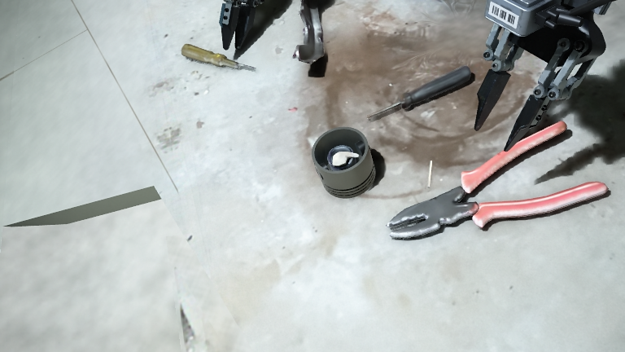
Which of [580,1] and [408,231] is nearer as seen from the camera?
[580,1]

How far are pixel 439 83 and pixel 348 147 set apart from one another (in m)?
0.136

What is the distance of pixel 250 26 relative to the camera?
80.4 centimetres

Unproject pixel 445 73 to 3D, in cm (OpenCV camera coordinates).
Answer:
(15.6, -12.0, 69.4)

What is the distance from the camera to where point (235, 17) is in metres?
0.770

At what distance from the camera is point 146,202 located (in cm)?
75.5

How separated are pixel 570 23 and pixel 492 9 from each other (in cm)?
5.8

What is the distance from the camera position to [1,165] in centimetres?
82.0

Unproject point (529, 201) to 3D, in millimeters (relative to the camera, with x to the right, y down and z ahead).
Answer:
(212, 25, 576)

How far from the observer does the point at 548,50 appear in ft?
1.614

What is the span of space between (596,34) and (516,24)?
8.0 cm

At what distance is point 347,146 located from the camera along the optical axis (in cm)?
66.1

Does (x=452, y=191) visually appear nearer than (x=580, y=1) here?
No

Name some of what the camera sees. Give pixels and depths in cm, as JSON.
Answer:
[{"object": "piston", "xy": [365, 169], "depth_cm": 62.3}, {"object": "cream scrap", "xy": [340, 161], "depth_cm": 63.1}, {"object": "yellow screwdriver", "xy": [195, 54], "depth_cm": 82.8}, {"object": "black screwdriver", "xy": [426, 92], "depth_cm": 68.4}, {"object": "red handled pliers", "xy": [438, 215], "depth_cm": 59.3}]

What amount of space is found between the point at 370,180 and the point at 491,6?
0.794 feet

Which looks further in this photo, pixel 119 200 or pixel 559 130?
pixel 119 200

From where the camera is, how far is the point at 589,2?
1.353ft

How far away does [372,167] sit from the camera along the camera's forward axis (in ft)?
2.095
